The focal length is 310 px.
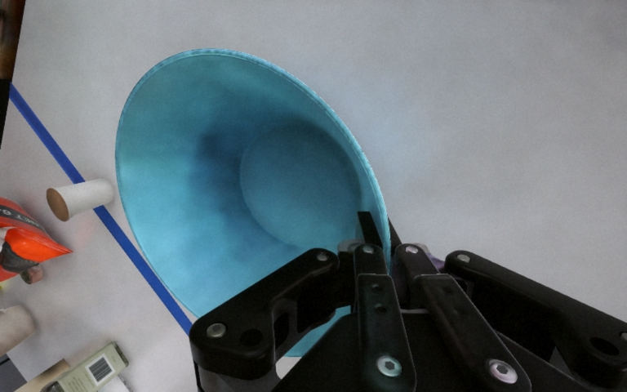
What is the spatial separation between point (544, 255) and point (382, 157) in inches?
3.95

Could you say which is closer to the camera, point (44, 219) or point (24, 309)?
point (44, 219)

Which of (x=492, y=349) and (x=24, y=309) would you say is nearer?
(x=492, y=349)

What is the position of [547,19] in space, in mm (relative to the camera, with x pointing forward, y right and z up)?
(134, 102, 77)

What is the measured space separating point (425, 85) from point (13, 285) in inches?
30.40

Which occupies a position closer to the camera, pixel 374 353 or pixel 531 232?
pixel 374 353

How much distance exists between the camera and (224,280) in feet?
0.737

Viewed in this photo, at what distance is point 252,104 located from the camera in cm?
18.5

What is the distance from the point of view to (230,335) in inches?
3.19

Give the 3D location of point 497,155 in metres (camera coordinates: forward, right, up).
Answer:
(0.159, 0.095, 0.021)

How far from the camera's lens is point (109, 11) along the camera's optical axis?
0.247 meters

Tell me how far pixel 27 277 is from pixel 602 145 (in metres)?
0.714

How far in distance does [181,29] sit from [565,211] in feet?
0.861

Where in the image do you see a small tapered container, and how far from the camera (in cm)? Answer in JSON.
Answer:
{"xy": [82, 200], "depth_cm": 29.6}

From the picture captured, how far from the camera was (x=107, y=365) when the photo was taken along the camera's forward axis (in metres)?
0.429

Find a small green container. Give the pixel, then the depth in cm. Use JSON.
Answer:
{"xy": [109, 365], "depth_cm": 43.1}

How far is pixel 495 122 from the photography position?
0.508 ft

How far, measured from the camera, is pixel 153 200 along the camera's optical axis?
0.213 meters

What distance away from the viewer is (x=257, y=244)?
241mm
